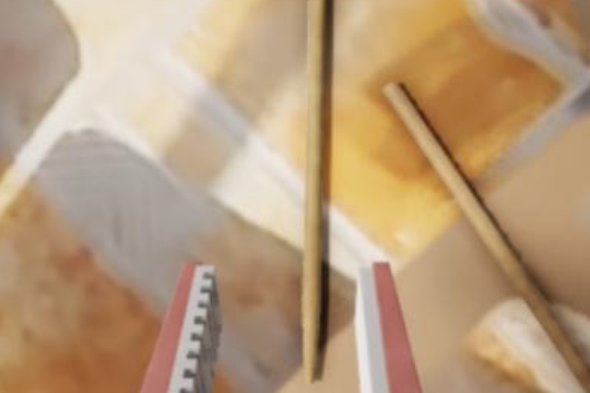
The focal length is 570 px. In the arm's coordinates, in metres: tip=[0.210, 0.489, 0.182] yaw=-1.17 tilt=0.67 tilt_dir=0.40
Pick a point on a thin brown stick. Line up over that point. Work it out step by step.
Thin brown stick: pixel (309, 195)
Going straight down, the gripper lands at: (296, 253)
Gap right in the image ≈ 0.005 m
Gap up in the image ≈ 0.023 m
Image right, in the arm's axes = (cos(yaw), sin(yaw)) = (cos(-1.17), sin(-1.17)) = (0.390, -0.921)
Image up, in the arm's axes = (-sin(yaw), cos(yaw)) = (0.921, 0.390)
Move = gap right × image right + gap up × image up = 0.005 × (0.390, -0.921) + 0.023 × (0.921, 0.390) = (0.023, 0.004) m
Target = tip + move = (0.210, 0.489) + (0.023, 0.004) = (0.233, 0.493) m
Length of the move = √(0.023² + 0.004²) = 0.023 m
Lined up to begin with (within 0.02 m)? 0.023 ≥ 0.02, so no
